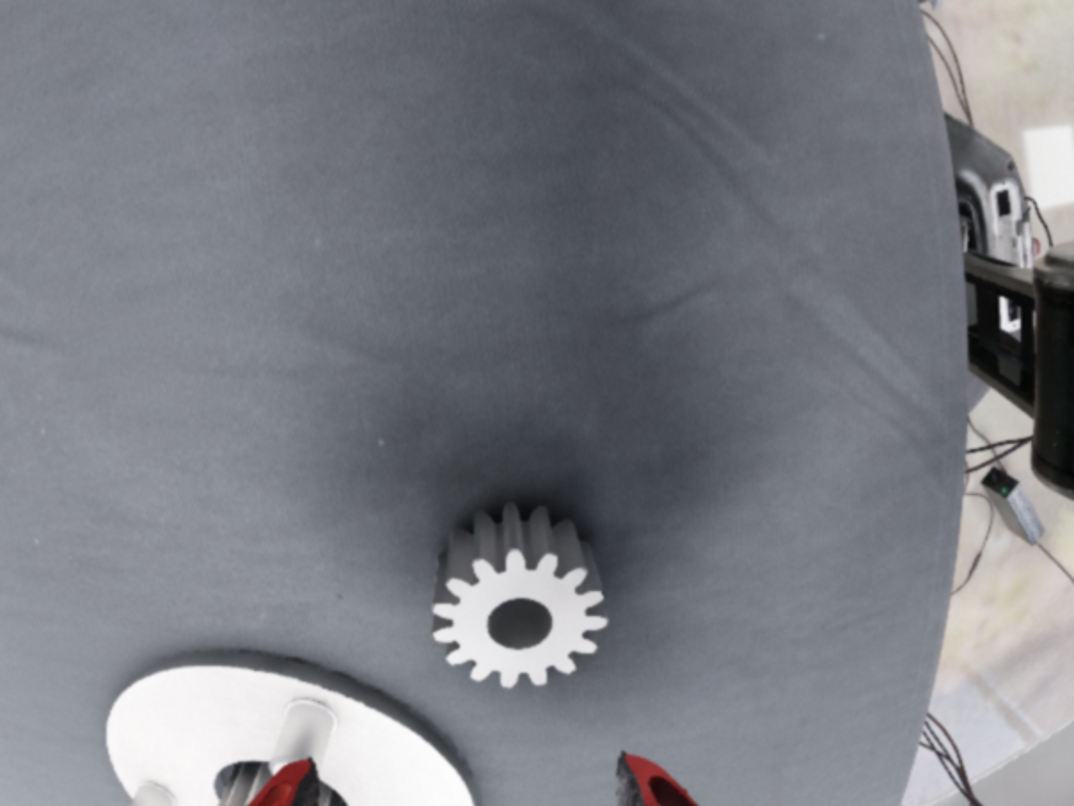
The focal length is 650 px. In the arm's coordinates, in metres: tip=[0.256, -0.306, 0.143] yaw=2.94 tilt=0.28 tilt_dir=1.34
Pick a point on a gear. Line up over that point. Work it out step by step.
Gear: pixel (549, 576)
Where the gripper would land: (472, 612)
Error right in the image ≈ 0.019 m
Error up in the image ≈ 0.028 m
Image right, in the arm's axes = (cos(yaw), sin(yaw)) = (cos(2.94), sin(2.94)) = (-0.980, 0.200)
Image up, in the arm's axes = (-sin(yaw), cos(yaw)) = (-0.200, -0.980)
Move = error right × image right + error up × image up = 0.019 × (-0.980, 0.200) + 0.028 × (-0.200, -0.980) = (-0.024, -0.024) m
Target = tip + move = (0.256, -0.306) + (-0.024, -0.024) = (0.232, -0.330) m
Length of the move = √((-0.024)² + (-0.024)²) = 0.034 m
Lined up before the move (within 0.02 m)? 0.034 ≥ 0.02, so no
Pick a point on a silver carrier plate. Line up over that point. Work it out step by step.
Silver carrier plate: pixel (322, 709)
Where the gripper would land: (472, 612)
Error right in the image ≈ -0.045 m
Error up in the image ≈ -0.034 m
Image right, in the arm's axes = (cos(yaw), sin(yaw)) = (cos(2.94), sin(2.94)) = (-0.980, 0.200)
Image up, in the arm's axes = (-sin(yaw), cos(yaw)) = (-0.200, -0.980)
Move = error right × image right + error up × image up = -0.045 × (-0.980, 0.200) + (-0.034) × (-0.200, -0.980) = (0.051, 0.024) m
Target = tip + move = (0.256, -0.306) + (0.051, 0.024) = (0.307, -0.282) m
Length of the move = √(0.051² + 0.024²) = 0.056 m
Lined up before the move (within 0.02 m)? 0.056 ≥ 0.02, so no
